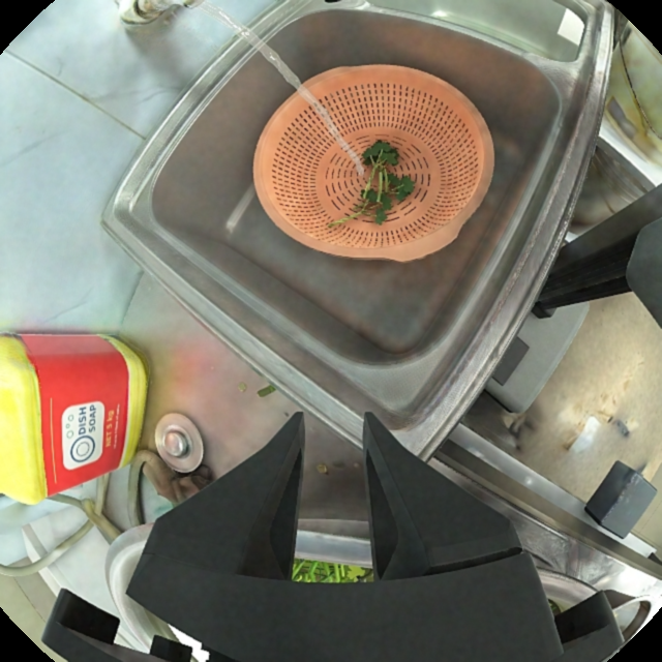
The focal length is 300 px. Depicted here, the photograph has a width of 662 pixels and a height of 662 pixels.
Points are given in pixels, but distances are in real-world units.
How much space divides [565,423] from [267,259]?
4.024ft

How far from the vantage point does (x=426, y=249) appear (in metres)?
0.277

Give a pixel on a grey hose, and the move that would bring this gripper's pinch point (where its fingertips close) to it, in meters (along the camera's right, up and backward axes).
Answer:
[86, 502], offset (-0.544, -0.343, -0.305)

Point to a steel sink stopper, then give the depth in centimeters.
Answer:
(188,449), 35.9 centimeters

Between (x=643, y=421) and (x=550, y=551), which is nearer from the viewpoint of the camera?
(x=550, y=551)

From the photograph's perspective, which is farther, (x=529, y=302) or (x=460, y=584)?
(x=529, y=302)

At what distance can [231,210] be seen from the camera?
0.416 meters

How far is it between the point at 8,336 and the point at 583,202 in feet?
3.352

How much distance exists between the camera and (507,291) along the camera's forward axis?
0.618 ft

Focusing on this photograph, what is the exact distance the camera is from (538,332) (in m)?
0.770

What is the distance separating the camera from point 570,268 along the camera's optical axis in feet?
1.498

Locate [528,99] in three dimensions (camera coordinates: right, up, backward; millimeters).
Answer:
(236, 277, -222)

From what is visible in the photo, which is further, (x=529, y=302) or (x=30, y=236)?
(x=30, y=236)

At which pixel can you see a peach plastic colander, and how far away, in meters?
(310, 226), 0.365 meters

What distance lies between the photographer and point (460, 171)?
1.053 ft

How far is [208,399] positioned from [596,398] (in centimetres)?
135.7

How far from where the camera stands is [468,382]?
6.97 inches

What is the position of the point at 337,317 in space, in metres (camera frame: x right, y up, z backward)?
(0.009, 0.018, -0.375)

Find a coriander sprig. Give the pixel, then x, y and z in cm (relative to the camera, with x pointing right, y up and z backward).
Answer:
(404,190), at (9.8, 18.6, -35.5)

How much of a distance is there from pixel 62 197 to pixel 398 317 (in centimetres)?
44.3

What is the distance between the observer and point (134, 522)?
0.385 metres
